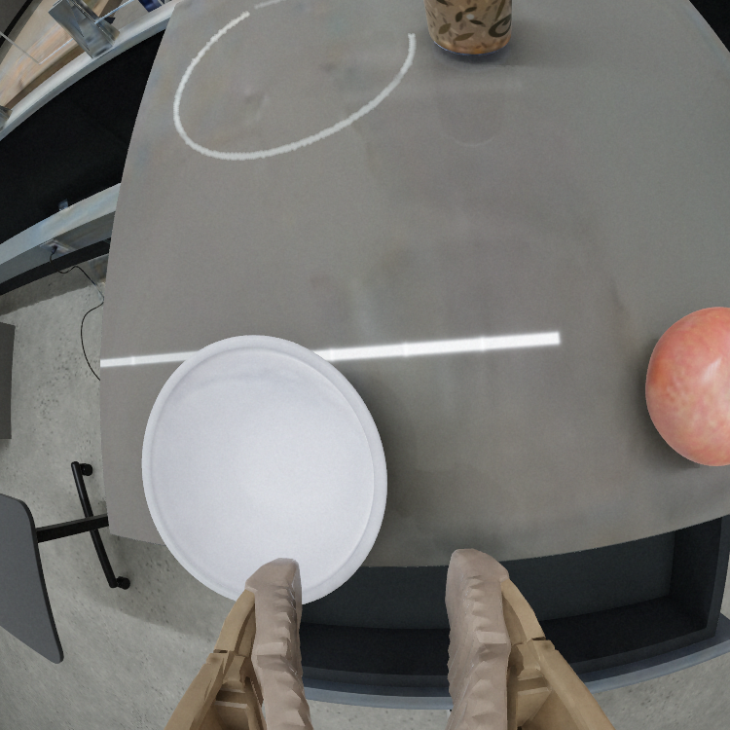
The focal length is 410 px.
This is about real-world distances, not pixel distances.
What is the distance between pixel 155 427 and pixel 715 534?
0.499 meters

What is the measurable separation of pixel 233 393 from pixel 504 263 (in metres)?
0.172

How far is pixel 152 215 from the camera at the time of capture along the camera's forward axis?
0.286m

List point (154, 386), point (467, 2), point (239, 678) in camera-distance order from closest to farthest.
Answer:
1. point (239, 678)
2. point (467, 2)
3. point (154, 386)

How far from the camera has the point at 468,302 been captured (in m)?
0.225

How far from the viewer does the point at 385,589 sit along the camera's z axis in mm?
440

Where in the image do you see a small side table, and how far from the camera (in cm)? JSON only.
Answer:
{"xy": [0, 565], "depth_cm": 57.5}

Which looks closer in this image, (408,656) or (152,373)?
(152,373)

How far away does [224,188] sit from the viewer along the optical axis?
0.893ft

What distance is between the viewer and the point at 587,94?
22.0cm

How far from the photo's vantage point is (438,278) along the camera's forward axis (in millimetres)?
230

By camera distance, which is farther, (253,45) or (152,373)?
(253,45)

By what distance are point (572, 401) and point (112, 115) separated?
0.962m

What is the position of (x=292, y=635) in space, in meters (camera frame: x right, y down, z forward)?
(-0.017, 0.064, 0.080)

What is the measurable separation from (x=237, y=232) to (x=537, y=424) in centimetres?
23.0

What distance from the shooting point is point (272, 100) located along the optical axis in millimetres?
274

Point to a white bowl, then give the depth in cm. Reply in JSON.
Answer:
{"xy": [237, 466], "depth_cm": 22.7}

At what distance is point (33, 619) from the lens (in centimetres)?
53.9

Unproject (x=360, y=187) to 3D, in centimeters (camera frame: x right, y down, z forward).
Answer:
(-0.3, -11.6, 24.8)
